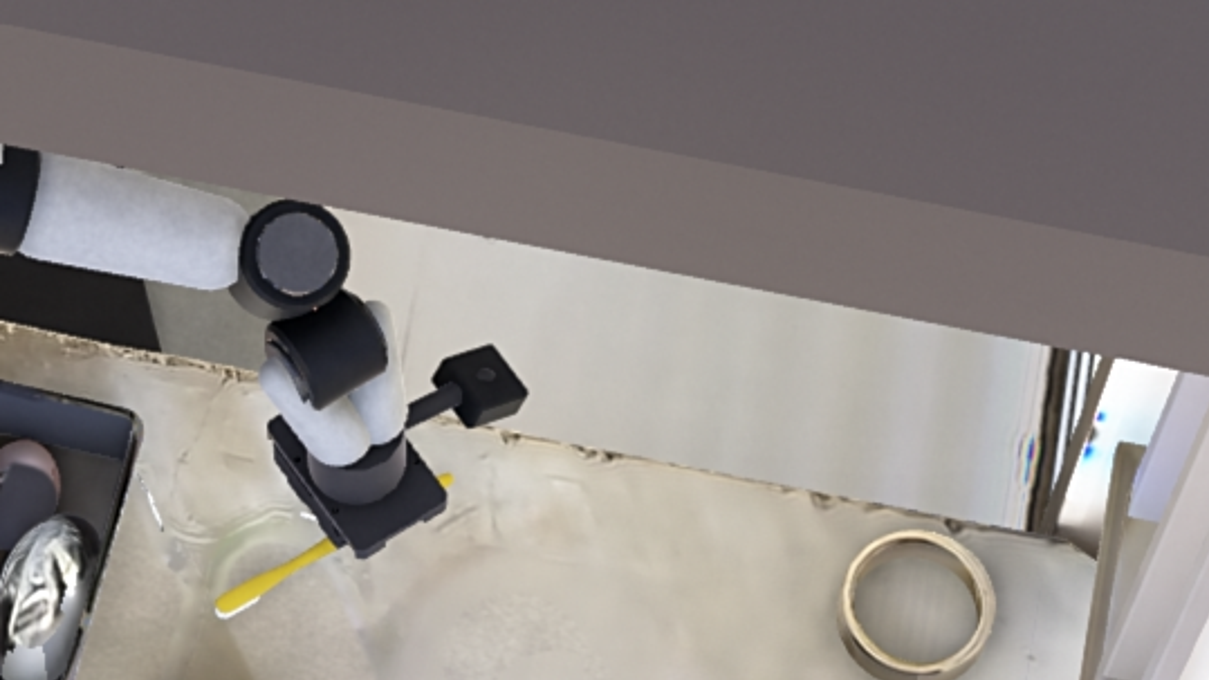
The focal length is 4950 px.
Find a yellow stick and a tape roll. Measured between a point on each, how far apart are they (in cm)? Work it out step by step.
Yellow stick: at (256, 589), depth ≈ 295.8 cm
Tape roll: at (869, 651), depth ≈ 299.1 cm
Offset across the image ≈ 36.9 cm
Depth offset = 299.1 - 295.8 = 3.3 cm
Distance = √(offset across the image² + depth offset²) = √(36.9² + 3.3²) = 37.0 cm
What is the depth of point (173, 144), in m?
1.149
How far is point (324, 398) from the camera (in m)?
2.805
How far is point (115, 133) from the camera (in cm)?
114.9
